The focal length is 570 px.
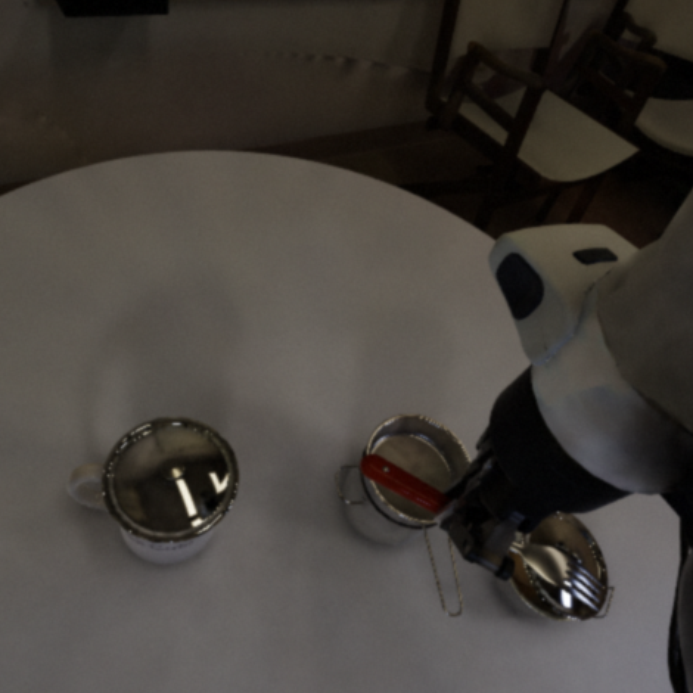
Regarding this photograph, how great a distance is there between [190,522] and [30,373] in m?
0.249

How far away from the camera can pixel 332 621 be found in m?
0.488

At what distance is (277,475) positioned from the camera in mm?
547

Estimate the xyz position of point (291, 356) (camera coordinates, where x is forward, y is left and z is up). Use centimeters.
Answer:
(62.6, 6.1, -1.1)

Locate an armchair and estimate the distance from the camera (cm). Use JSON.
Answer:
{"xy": [652, 124], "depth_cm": 193.2}

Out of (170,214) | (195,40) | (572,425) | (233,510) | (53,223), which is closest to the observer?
(572,425)

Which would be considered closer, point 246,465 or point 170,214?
point 246,465

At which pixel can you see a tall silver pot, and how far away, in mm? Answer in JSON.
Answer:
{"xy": [372, 530], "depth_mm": 515}

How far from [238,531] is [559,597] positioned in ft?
0.956

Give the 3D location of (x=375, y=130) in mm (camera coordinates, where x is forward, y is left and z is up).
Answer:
(1995, -97, 740)

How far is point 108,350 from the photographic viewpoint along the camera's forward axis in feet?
1.872

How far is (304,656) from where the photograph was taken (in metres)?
0.467

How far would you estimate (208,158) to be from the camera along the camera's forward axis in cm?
76.1

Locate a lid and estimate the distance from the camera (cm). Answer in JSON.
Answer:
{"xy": [145, 479], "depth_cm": 40.8}

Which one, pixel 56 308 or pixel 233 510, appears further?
pixel 56 308

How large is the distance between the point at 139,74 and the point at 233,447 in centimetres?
119.7

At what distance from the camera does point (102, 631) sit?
43.8 centimetres

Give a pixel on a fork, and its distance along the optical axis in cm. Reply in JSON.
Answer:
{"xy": [553, 572], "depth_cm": 39.4}

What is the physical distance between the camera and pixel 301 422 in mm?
585

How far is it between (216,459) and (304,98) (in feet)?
5.007

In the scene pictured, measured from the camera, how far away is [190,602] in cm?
46.6
